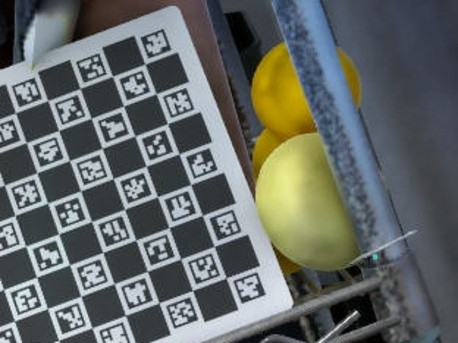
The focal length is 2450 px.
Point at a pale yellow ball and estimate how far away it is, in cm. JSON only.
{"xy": [325, 242], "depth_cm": 135.3}
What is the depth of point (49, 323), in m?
1.38
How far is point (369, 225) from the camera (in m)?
1.35
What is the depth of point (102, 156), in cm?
140.2
